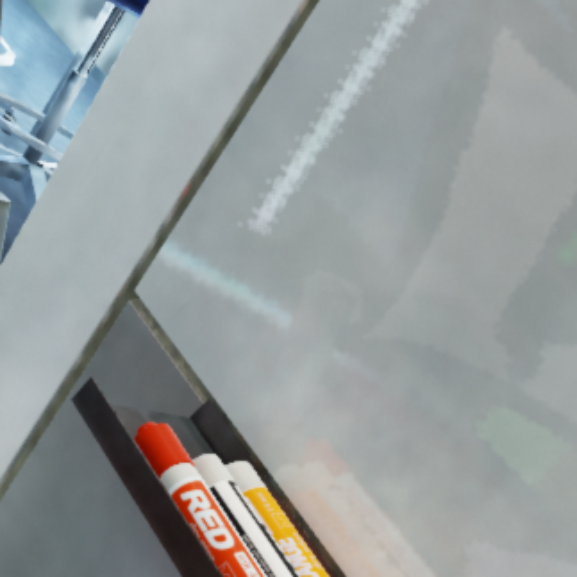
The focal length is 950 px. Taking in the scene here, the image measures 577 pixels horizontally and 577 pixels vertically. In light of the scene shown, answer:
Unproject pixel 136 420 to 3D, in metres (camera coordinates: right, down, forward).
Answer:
(-0.072, 0.063, 0.448)

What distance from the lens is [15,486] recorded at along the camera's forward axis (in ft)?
1.88

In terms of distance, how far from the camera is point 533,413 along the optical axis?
1.220ft

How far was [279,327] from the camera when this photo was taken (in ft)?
1.52

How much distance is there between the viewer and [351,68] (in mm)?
463

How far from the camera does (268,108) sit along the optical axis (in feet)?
1.61

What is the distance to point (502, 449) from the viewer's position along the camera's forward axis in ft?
1.24

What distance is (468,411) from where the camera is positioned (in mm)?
390

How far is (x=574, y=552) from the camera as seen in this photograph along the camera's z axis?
0.35 meters

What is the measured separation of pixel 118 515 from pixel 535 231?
0.27 metres

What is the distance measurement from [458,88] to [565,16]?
0.05 m

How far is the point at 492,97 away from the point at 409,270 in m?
0.08

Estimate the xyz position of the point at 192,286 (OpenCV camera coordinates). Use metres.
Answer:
(-0.050, 0.000, 0.506)

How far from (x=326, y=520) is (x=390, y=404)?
62 millimetres
